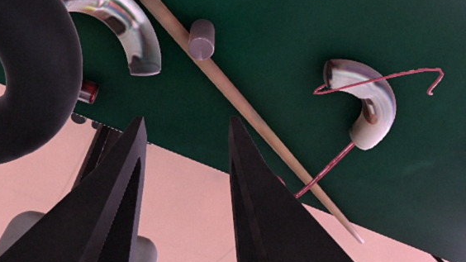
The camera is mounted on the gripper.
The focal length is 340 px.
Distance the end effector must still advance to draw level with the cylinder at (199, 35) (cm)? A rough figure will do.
3 centimeters.
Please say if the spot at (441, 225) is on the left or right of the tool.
Right.
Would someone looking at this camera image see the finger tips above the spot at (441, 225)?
Yes.
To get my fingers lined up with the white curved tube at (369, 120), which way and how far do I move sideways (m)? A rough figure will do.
0.09 meters right.
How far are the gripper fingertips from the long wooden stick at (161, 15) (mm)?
49 millimeters.
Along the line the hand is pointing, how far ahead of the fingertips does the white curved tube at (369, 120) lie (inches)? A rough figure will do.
1 inch.
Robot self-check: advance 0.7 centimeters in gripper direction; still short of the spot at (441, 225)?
Yes.
